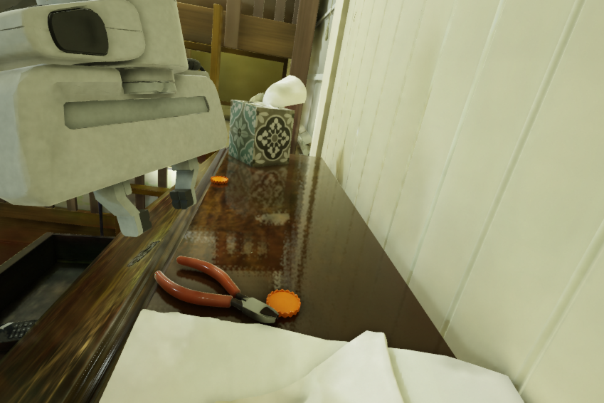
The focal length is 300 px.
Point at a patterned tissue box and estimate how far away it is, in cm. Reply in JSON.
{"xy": [262, 130], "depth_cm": 66.5}
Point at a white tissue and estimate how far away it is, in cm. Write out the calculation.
Pixel: (297, 93)
Endpoints: (264, 95), (305, 87)
Size in pixels = √((305 - 264)² + (95 - 87)²) = 42 px
True size ≈ 10.6 cm
Depth = focal length · true size / size in pixels = 300 · 10.6 / 42 = 75.7 cm
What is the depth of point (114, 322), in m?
0.241
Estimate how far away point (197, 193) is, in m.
0.508
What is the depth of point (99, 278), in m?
0.442
